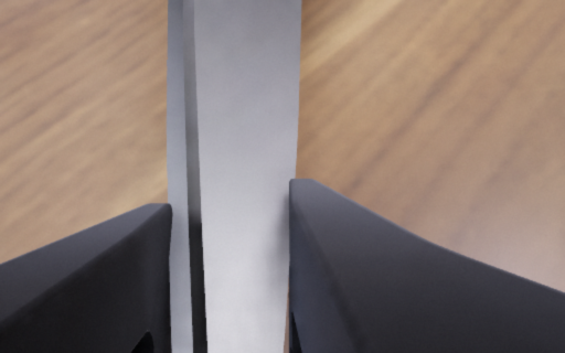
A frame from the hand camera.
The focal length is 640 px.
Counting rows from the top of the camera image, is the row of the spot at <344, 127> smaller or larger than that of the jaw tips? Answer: Smaller.
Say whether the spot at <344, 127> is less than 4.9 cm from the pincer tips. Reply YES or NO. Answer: NO.
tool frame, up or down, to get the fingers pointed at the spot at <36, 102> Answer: Down.
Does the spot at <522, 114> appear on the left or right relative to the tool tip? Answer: Right.
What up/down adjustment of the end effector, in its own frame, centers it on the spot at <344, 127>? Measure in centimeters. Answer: 1.9 cm down.
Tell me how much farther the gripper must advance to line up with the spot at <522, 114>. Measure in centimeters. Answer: 7.9 cm.
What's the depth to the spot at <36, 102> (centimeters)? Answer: 15.2 cm.
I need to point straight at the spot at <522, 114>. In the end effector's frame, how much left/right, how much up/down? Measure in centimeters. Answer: 6.2 cm right, 1.7 cm down.
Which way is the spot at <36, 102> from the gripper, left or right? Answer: Left.
